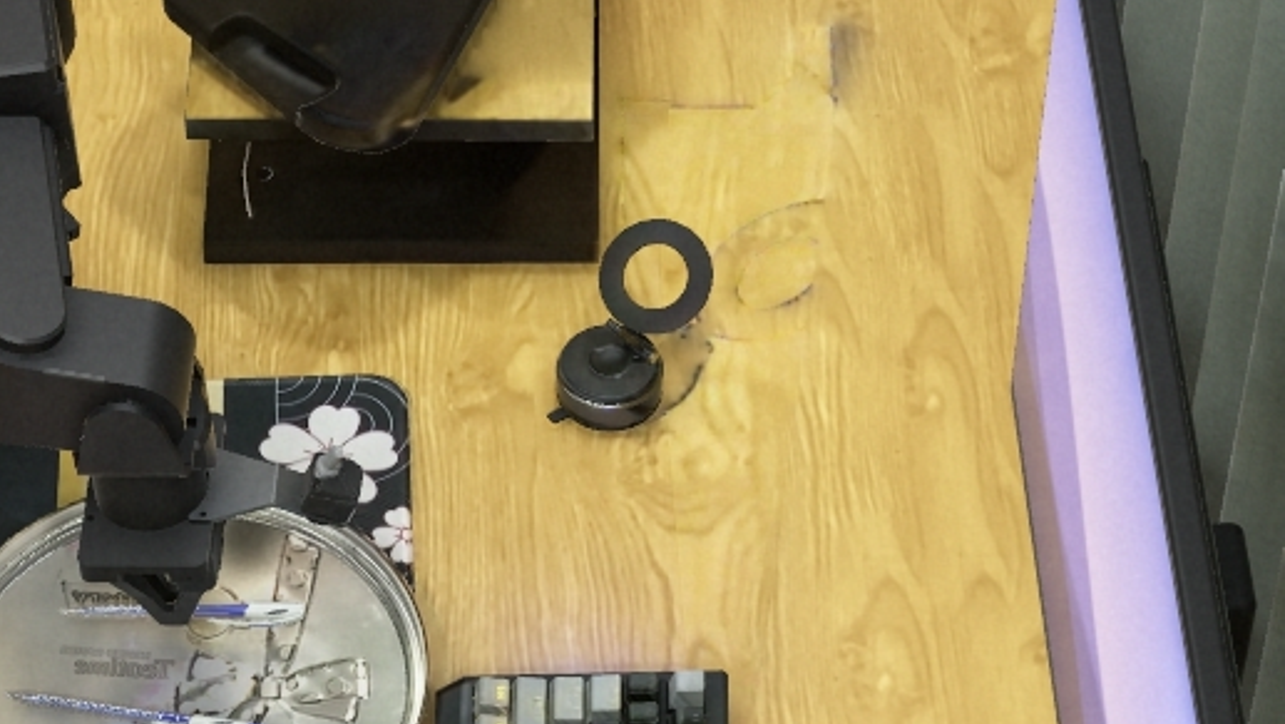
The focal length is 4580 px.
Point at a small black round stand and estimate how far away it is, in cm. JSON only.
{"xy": [597, 366], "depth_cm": 245.7}
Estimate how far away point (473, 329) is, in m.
2.51
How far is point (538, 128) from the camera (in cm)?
244.9
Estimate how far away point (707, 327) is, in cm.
250.4
